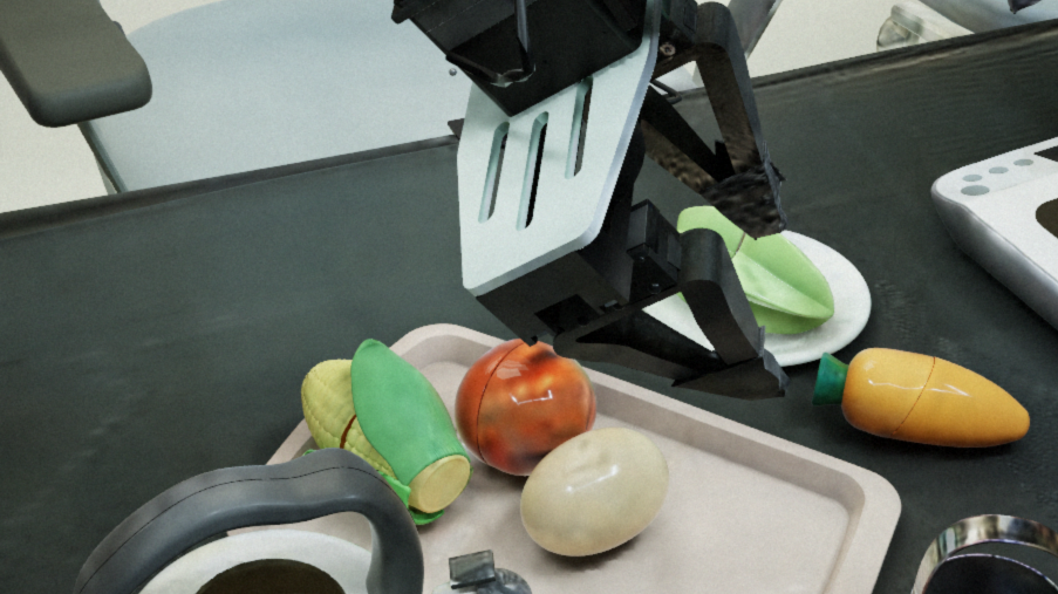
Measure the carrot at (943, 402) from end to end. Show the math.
Actual size ≈ 8.4 cm
Edge pixels: (816, 379), (1029, 419)
Size in the image = √((1029 − 816)² + (419 − 379)²) = 217 px
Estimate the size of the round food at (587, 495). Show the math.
Actual size ≈ 5.7 cm
Edge pixels: (525, 526), (664, 457)
Size in the image = √((664 − 525)² + (526 − 457)²) = 155 px
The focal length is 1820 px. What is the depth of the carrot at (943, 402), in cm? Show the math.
Depth = focal length × actual size / size in the image = 1820 × 8.4 / 217 = 70.5 cm
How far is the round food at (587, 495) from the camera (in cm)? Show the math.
Depth = focal length × actual size / size in the image = 1820 × 5.7 / 155 = 66.9 cm
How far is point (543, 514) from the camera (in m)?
0.641
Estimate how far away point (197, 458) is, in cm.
70.6
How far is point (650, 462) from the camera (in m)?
0.654
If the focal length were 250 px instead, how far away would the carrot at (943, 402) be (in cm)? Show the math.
Depth = focal length × actual size / size in the image = 250 × 8.4 / 217 = 9.7 cm
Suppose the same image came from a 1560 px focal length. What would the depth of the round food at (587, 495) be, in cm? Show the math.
Depth = focal length × actual size / size in the image = 1560 × 5.7 / 155 = 57.4 cm
